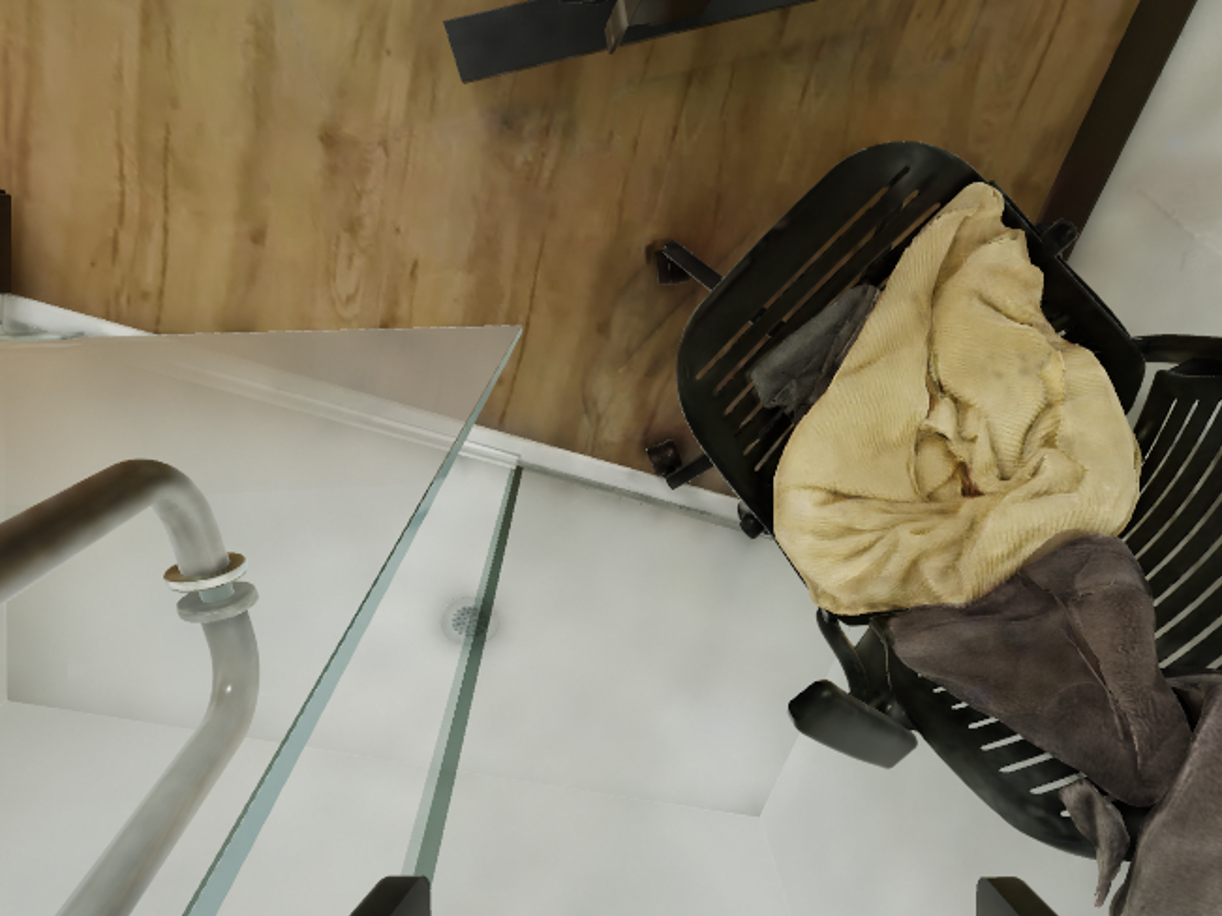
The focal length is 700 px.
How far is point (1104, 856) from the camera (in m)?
0.548
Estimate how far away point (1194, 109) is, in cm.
97.0
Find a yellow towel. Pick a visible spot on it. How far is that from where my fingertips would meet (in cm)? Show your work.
Where the fingertips would meet: pixel (699, 894), depth: about 12.4 cm
Yellow towel: pixel (973, 395), depth: about 75.4 cm
Ahead = object depth - fingertip depth = 75.4 - 12.4 = 63.0 cm
Right of the fingertips: about 30.6 cm
Down from the fingertips: about -21.9 cm
Straight-line distance = sqrt(ahead^2 + right^2 + down^2) = sqrt(63.0^2 + 30.6^2 + (-21.9)^2) = 73.4 cm
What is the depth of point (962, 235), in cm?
72.8
